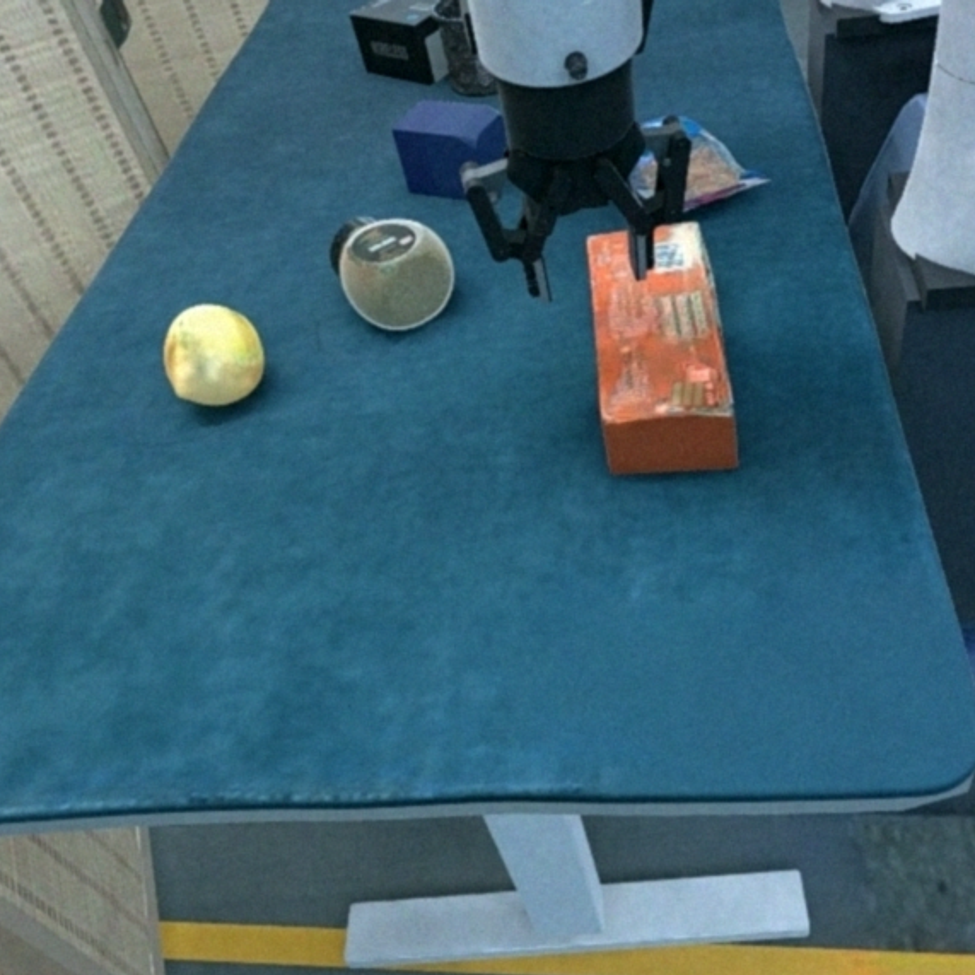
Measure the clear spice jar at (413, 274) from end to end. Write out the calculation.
Actual size ≈ 9.2 cm
Opposite edges: (340, 274), (453, 274)
Size in the image = 453 - 340 = 113 px
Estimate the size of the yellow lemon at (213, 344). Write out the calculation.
Actual size ≈ 7.5 cm
Opposite edges: (213, 306), (213, 404)
Size in the image = 404 - 306 = 98 px
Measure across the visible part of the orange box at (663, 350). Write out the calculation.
Actual size ≈ 8.7 cm
Opposite edges: (597, 359), (723, 343)
Size in the image = sqrt((723 - 597)^2 + (359 - 343)^2) = 127 px
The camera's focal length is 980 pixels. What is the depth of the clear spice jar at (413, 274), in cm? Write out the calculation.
Distance from the camera = focal length * actual size / size in the image = 980 * 9.2 / 113 = 79.8 cm
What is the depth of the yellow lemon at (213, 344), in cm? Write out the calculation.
Distance from the camera = focal length * actual size / size in the image = 980 * 7.5 / 98 = 75.0 cm
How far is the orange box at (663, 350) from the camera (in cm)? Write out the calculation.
Distance from the camera = focal length * actual size / size in the image = 980 * 8.7 / 127 = 67.1 cm
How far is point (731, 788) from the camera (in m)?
0.506
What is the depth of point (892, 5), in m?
1.069
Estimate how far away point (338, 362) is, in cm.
79.9
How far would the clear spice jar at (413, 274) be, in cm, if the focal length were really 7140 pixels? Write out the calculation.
Distance from the camera = focal length * actual size / size in the image = 7140 * 9.2 / 113 = 581.3 cm
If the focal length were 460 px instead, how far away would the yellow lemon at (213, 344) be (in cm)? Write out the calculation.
Distance from the camera = focal length * actual size / size in the image = 460 * 7.5 / 98 = 35.2 cm
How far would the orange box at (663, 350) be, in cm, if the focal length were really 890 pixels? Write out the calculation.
Distance from the camera = focal length * actual size / size in the image = 890 * 8.7 / 127 = 61.0 cm
